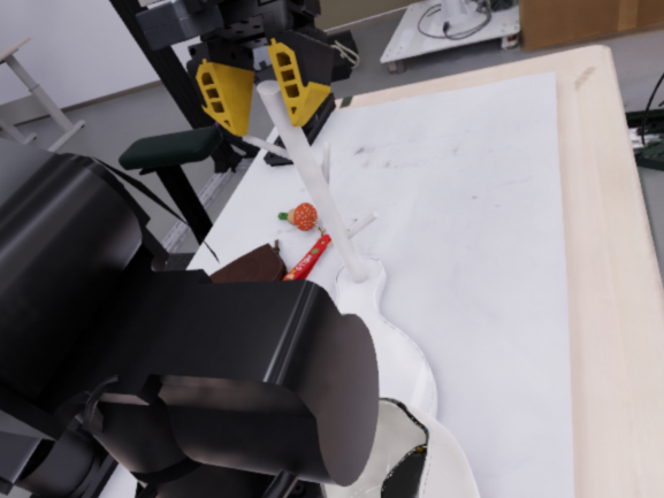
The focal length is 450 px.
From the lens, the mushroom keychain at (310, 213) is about 61.8 cm away.
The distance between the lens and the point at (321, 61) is 34.7 cm.
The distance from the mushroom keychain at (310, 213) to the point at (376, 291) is 17.4 cm.
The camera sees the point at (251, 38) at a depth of 37.5 cm.
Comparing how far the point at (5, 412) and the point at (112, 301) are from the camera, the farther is the point at (112, 301).
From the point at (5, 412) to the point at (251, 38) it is 33.4 cm.
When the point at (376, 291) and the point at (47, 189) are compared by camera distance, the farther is the point at (376, 291).
